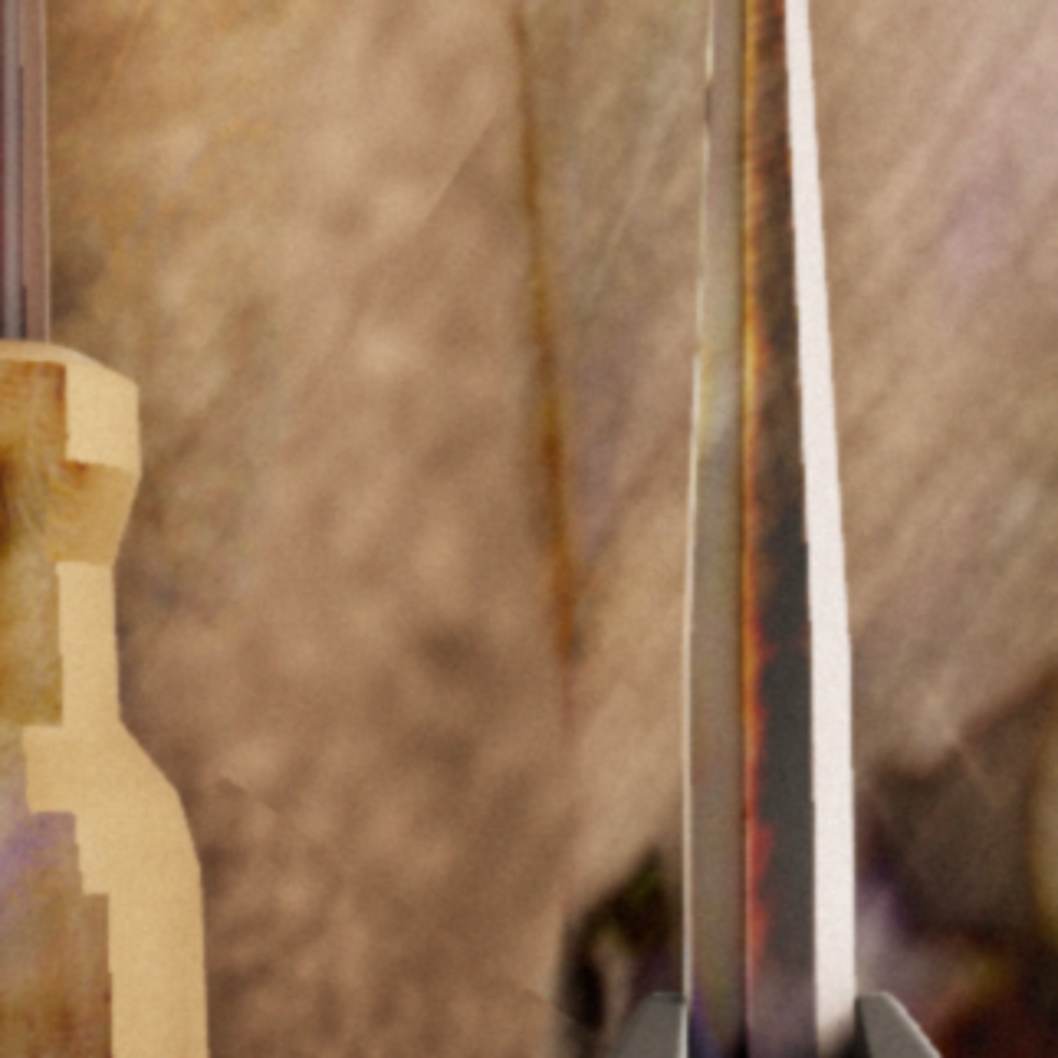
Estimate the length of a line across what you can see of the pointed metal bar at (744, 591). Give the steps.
Actual size ~ 1.2 cm
Opposite edges: (687, 592), (844, 590)
Size in pixels = sqrt((844 - 687)**2 + (592 - 590)**2) = 157 px
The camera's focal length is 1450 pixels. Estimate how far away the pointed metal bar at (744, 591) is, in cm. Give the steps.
Distance = focal length * actual size / size in pixels = 1450 * 1.2 / 157 = 11.1 cm
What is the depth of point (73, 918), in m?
0.11
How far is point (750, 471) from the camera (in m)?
0.11
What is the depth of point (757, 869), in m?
0.10
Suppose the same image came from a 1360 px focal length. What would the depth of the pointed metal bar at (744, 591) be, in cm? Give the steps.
Distance = focal length * actual size / size in pixels = 1360 * 1.2 / 157 = 10.4 cm
